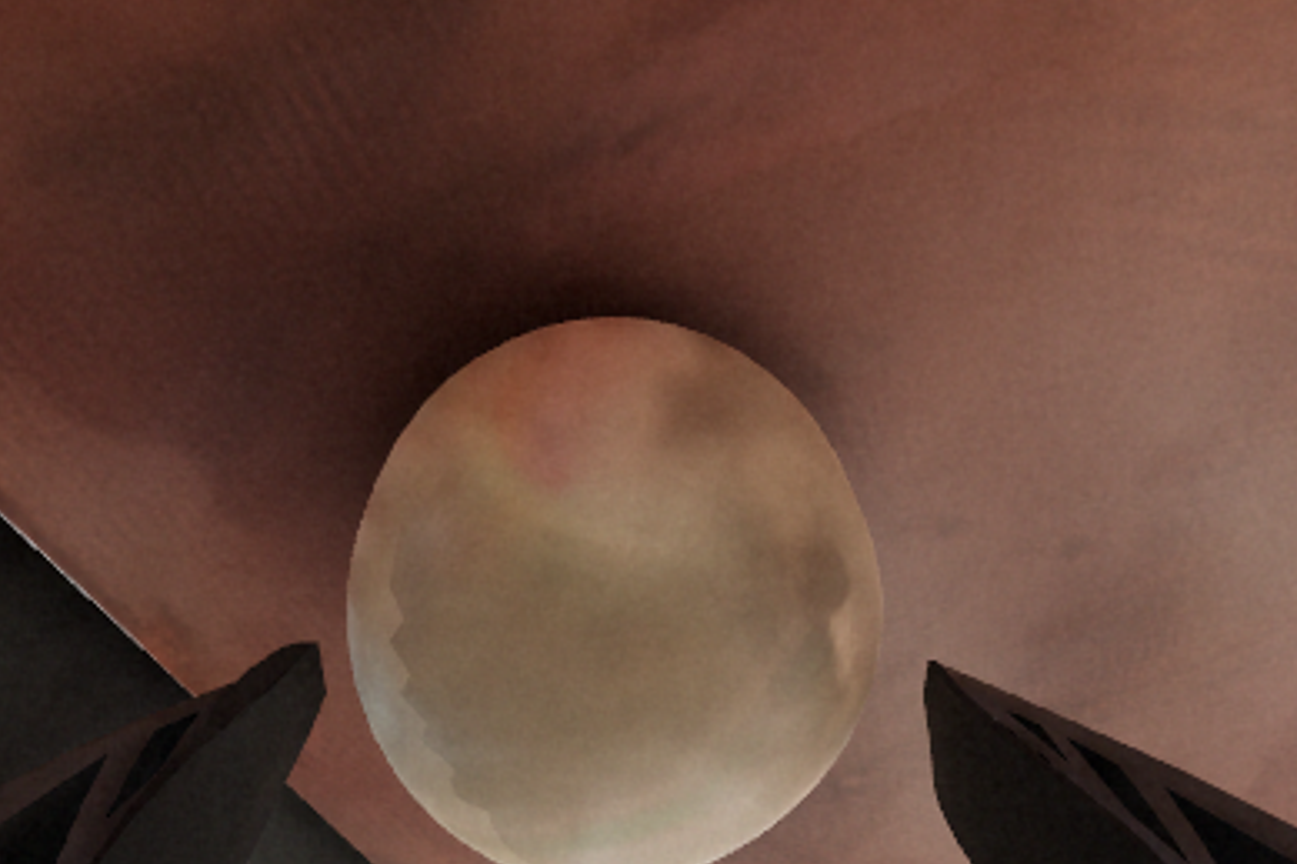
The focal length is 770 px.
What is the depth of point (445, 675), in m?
0.084
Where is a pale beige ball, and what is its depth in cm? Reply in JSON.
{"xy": [661, 628], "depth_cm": 7.9}
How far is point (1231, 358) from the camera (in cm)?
12.0
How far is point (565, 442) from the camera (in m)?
0.084
